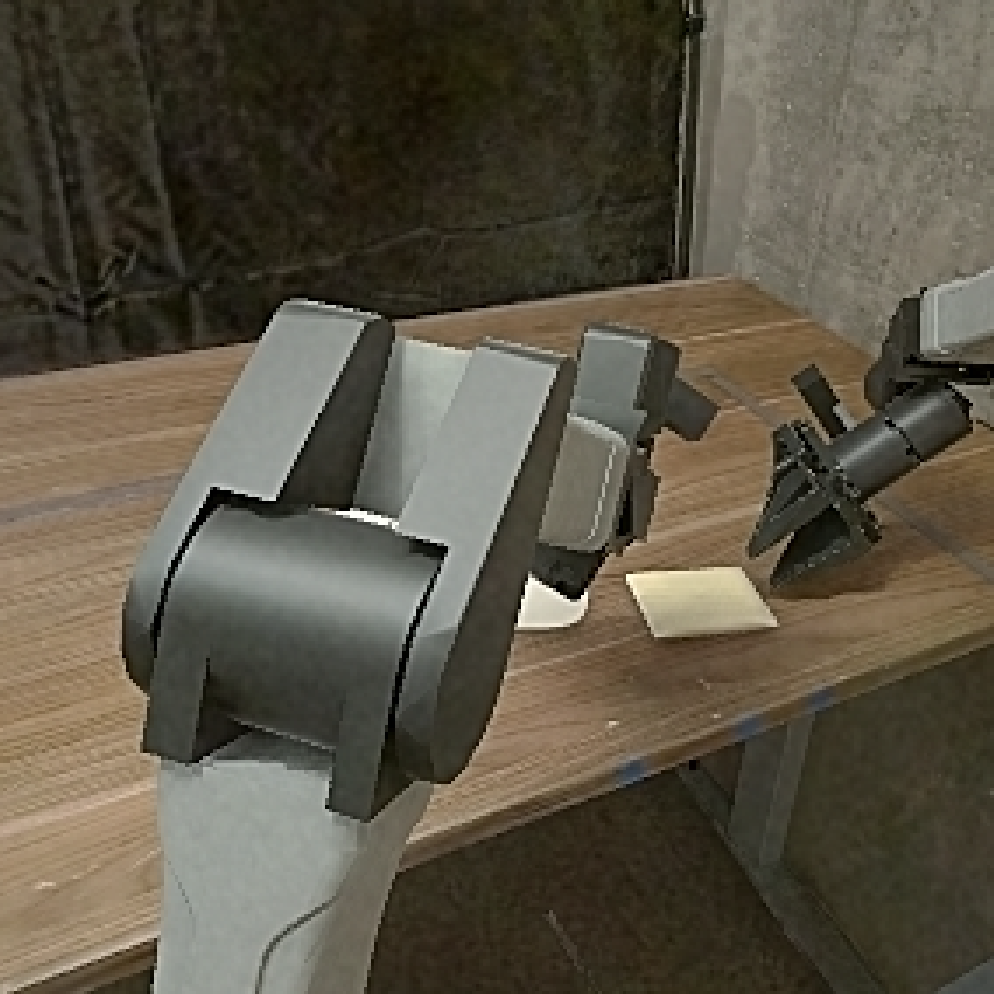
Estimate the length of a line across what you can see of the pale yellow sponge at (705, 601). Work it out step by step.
True size ≈ 10.1 cm
Edge pixels: (640, 605), (762, 598)
Apparent size = sqrt((762 - 640)^2 + (605 - 598)^2) = 122 px
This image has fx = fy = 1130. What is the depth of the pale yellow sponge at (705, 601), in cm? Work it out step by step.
Depth = focal length * true size / apparent size = 1130 * 10.1 / 122 = 93.5 cm
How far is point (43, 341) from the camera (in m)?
1.183
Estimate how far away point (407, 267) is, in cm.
137.9
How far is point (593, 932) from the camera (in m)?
1.653
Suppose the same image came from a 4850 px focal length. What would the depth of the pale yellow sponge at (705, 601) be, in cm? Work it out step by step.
Depth = focal length * true size / apparent size = 4850 * 10.1 / 122 = 401.5 cm
